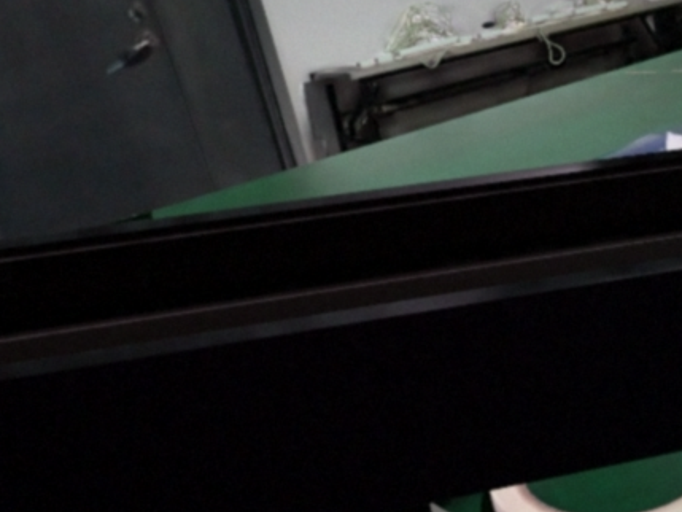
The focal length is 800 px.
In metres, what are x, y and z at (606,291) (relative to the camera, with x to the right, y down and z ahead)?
(0.048, 0.006, 0.138)

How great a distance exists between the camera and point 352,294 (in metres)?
0.200

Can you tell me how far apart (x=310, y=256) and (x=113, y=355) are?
63 millimetres

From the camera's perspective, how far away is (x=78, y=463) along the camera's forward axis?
148 millimetres

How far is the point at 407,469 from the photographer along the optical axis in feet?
0.506

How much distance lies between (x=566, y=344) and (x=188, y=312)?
0.092 metres

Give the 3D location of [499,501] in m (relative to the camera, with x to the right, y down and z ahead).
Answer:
(0.060, 0.093, 0.294)

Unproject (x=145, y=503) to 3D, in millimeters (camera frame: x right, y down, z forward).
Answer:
(-34, 45, 154)

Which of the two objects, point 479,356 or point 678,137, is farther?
point 678,137

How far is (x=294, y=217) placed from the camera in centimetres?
18.6

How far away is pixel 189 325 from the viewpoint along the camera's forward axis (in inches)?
7.93

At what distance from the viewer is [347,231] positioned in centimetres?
19.2

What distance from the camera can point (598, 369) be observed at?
0.480 feet

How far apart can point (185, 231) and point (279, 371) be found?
5.5 centimetres

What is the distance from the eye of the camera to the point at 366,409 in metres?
0.147

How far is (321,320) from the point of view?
0.142 metres

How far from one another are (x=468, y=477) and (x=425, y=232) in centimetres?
6.2

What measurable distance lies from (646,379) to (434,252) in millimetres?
65

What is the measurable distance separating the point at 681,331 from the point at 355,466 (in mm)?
67
